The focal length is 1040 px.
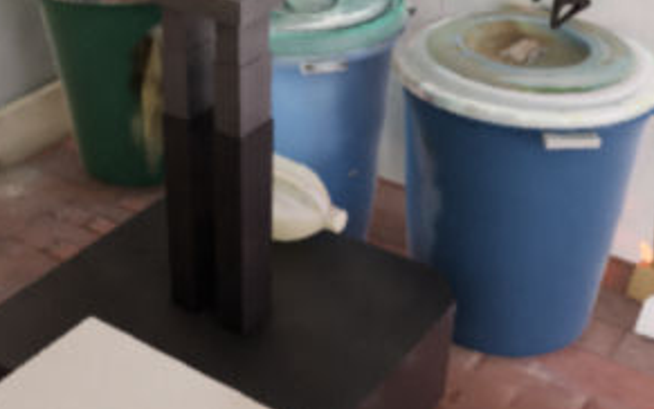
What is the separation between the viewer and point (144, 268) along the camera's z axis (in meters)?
1.779

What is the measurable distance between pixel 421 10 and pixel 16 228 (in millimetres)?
1020

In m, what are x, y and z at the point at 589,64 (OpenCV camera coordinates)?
(0.441, -0.236, 1.768)

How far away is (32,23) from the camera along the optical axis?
2.476m

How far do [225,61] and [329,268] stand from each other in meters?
0.516

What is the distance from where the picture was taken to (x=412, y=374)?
5.460ft

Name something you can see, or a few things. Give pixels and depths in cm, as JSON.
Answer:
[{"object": "blue bucket", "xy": [524, 201], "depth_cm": 177.4}]

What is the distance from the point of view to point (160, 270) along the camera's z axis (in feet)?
5.824

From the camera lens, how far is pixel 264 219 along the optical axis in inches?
62.07

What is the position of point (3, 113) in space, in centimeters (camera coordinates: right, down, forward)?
(-77.3, -21.7, 245.3)

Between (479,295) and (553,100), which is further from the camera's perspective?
(479,295)

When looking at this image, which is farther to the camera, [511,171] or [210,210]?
[511,171]

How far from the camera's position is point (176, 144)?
5.007 ft

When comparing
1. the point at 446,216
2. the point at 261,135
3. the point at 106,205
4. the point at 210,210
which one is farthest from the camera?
the point at 106,205

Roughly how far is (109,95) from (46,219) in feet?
1.042

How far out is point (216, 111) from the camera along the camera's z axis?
145.4cm

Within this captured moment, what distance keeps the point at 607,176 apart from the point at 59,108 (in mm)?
1436

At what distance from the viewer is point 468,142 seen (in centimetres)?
174.6
